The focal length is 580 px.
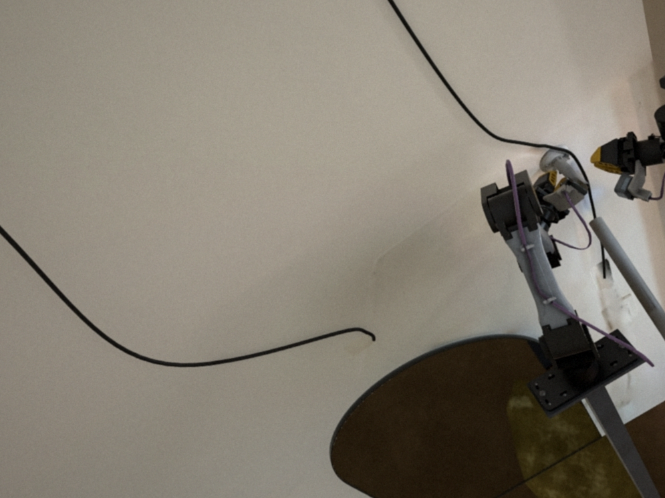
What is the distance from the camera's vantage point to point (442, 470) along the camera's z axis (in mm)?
2214

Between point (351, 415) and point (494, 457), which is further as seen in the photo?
point (494, 457)

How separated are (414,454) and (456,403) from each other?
287mm

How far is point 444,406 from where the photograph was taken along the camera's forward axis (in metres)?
1.905

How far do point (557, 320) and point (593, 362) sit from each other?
0.117m

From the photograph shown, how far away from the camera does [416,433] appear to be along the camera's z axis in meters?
1.963

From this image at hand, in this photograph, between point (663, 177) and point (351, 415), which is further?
point (351, 415)

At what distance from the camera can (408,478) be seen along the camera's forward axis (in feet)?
7.105

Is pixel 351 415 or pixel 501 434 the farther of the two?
pixel 501 434

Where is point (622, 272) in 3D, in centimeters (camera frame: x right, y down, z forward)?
(64.0, 5.2, 126.7)

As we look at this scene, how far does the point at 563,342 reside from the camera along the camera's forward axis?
1.034 meters

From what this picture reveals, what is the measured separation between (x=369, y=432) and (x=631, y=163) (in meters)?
1.138

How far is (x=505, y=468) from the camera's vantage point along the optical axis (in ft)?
7.797

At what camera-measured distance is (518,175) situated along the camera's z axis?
1064mm

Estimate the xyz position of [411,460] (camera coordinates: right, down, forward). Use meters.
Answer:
(0.285, 0.763, 2.079)

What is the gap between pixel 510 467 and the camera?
7.836 feet

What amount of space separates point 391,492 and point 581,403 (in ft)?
2.633
